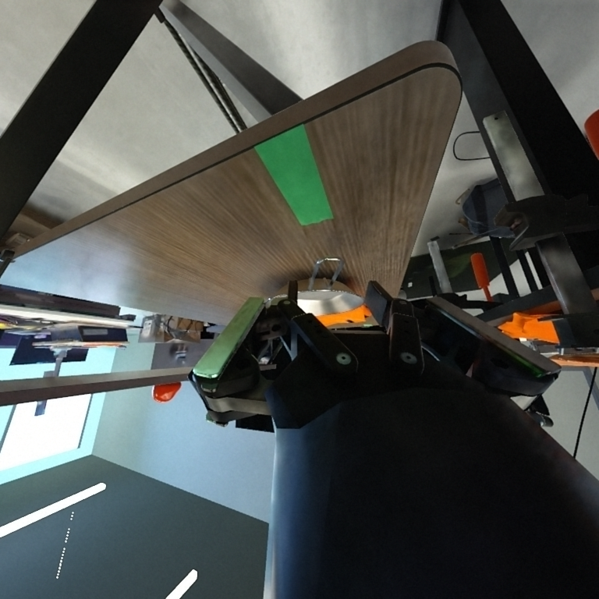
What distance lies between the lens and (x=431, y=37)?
1.651 ft

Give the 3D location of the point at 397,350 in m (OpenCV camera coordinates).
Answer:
(0.040, 0.021, 0.079)

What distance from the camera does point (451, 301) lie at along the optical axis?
0.40 m

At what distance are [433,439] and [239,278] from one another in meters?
0.23

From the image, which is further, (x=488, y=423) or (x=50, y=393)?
(x=50, y=393)

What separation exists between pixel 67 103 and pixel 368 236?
33.0 centimetres

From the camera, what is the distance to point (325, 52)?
0.53 meters

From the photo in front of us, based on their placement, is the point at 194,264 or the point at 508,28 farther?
the point at 508,28

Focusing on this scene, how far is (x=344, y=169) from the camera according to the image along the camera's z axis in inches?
3.87

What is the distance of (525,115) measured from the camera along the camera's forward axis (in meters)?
0.29

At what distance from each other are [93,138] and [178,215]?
3.484ft

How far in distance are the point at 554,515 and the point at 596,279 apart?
0.24 meters

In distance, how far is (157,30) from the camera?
49.0 centimetres

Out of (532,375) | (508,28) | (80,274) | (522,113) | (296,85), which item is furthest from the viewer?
(296,85)

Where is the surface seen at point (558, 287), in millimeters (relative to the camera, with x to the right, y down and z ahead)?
(220, -10, 164)

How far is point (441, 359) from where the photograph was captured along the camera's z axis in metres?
0.11

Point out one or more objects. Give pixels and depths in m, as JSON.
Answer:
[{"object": "silver pan", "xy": [333, 300], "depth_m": 0.308}, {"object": "clamp", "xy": [547, 228], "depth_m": 0.169}]

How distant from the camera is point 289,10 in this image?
463 mm
